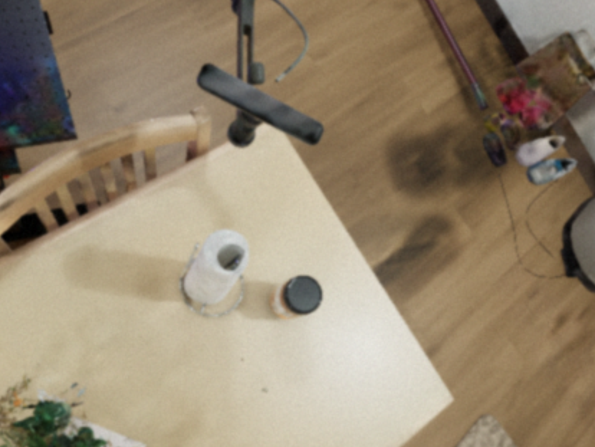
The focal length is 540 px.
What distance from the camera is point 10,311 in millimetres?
962

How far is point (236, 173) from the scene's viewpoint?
115.6 cm

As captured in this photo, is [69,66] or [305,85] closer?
[69,66]

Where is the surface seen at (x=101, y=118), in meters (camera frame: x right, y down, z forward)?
(-0.657, -0.349, 1.847)

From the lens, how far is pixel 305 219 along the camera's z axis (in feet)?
3.864

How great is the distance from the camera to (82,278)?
1012 millimetres

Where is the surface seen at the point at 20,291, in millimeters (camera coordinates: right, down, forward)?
(-499, 123, 975)

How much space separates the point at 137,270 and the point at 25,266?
19.5 cm

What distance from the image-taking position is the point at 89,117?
72.30 inches

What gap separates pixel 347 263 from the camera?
1182 millimetres

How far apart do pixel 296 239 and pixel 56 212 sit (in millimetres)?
884

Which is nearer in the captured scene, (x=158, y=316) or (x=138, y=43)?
(x=158, y=316)

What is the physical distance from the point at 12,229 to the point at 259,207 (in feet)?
2.790

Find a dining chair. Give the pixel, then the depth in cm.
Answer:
(12,204), 91.4 cm

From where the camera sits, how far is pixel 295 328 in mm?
1110

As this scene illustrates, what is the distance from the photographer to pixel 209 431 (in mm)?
1008

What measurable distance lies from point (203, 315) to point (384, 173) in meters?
1.259

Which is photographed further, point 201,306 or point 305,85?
point 305,85
